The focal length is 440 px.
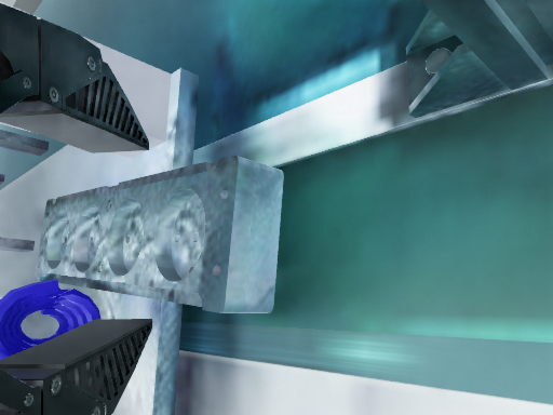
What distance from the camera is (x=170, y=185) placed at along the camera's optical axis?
182mm

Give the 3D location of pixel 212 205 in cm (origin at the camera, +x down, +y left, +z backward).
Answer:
(-0.1, 2.3, -15.8)

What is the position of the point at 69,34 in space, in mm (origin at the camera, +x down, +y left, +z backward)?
(-55, 66, -140)

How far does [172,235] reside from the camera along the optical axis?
0.623 feet

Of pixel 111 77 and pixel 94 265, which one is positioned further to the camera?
pixel 94 265

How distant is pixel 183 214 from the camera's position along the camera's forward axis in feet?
0.61

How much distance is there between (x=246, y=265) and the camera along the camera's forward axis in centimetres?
15.1

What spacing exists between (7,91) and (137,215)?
111 millimetres

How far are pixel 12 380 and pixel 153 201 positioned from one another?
94 millimetres

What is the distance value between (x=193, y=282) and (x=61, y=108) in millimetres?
71

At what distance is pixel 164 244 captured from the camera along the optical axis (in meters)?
0.19

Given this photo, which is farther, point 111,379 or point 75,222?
point 75,222

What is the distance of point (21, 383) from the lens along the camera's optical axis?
11.1 centimetres

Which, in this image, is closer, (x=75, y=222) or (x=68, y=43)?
(x=68, y=43)

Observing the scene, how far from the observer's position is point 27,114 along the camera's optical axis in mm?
136

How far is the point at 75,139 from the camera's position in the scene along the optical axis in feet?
0.57

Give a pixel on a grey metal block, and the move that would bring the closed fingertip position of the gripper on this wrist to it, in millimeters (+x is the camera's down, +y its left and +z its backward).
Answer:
(215,217), offset (-9, -47, 52)

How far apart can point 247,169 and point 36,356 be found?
9.2 cm
